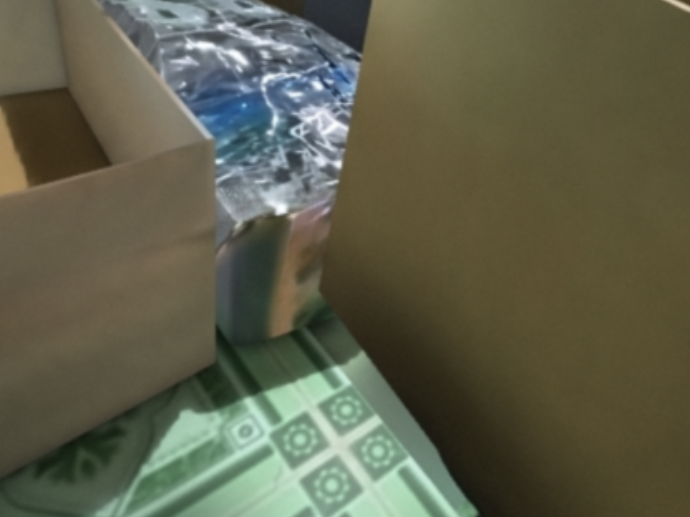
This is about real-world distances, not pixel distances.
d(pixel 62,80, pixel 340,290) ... 64.9 cm.
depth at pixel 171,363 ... 49.6 cm.
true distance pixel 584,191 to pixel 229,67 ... 46.3 cm.
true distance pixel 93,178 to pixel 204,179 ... 7.3 cm.
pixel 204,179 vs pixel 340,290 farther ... Pixel 204,179.
